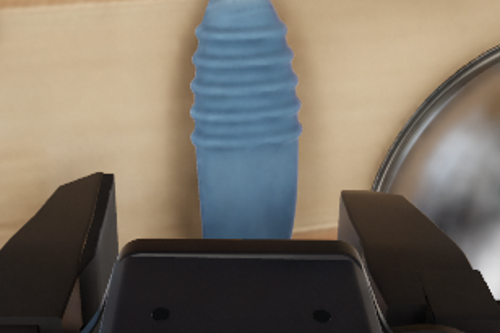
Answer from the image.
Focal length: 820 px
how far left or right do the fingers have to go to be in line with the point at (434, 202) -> Right by 4.5 cm
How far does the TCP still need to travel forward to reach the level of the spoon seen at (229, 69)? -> 0.8 cm
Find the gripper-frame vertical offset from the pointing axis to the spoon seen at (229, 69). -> Up by 3.1 cm
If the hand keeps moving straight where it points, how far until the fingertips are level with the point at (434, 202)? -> 1.7 cm
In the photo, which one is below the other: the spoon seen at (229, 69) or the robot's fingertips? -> The robot's fingertips
